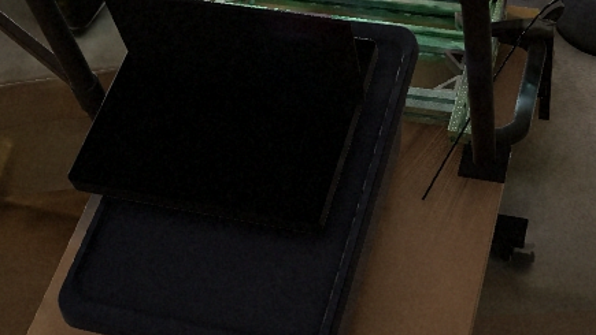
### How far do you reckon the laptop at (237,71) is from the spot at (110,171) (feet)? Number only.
0.7

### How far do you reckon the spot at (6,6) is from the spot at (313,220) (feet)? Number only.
4.4

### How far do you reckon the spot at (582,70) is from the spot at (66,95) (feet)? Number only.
4.2

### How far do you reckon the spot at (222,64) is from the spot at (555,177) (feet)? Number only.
4.2

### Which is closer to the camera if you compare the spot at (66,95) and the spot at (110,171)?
spot at (110,171)

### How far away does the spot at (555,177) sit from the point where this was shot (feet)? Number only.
7.9

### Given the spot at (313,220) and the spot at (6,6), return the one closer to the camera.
spot at (313,220)

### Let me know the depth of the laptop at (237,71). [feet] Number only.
4.5

